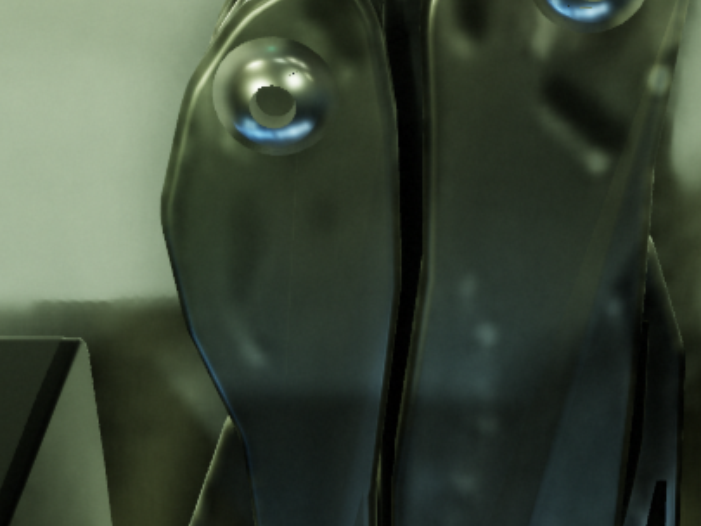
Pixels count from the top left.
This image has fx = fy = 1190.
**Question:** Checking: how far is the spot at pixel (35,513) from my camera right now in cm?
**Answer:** 7.6 cm

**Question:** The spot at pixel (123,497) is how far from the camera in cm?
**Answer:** 10.2 cm

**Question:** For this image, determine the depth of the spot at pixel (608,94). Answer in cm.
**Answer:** 6.6 cm

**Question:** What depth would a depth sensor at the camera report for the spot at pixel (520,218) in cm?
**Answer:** 7.0 cm

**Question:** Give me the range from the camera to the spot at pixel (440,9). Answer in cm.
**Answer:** 6.4 cm

